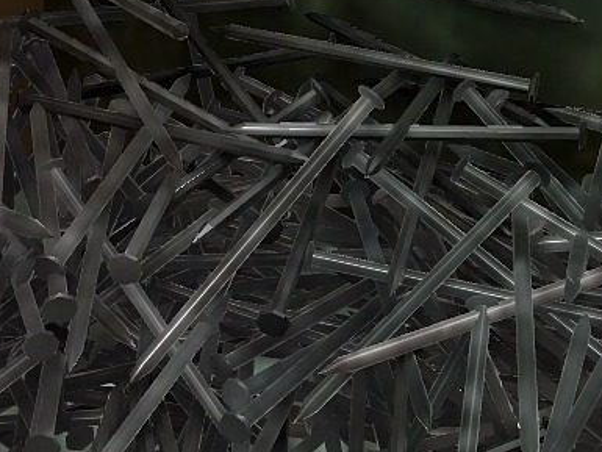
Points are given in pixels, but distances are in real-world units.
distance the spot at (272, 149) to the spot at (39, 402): 6.7 centimetres
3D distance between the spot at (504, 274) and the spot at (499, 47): 6.3 centimetres
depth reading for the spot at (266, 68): 35.3 centimetres
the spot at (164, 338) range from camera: 28.1 centimetres
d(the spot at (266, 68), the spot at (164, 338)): 9.5 centimetres
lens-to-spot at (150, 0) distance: 35.7 centimetres
